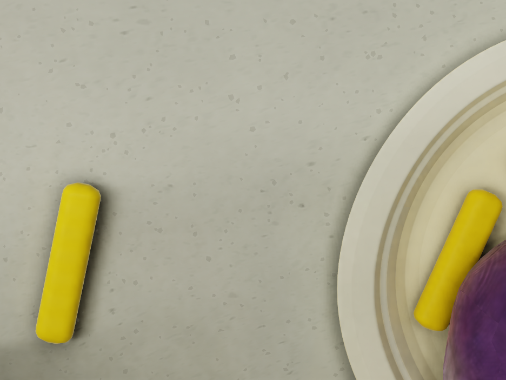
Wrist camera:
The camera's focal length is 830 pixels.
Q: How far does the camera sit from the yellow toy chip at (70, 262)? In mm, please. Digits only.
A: 272
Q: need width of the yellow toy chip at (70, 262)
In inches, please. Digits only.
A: 0.5
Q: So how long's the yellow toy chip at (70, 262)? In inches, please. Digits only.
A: 2.1
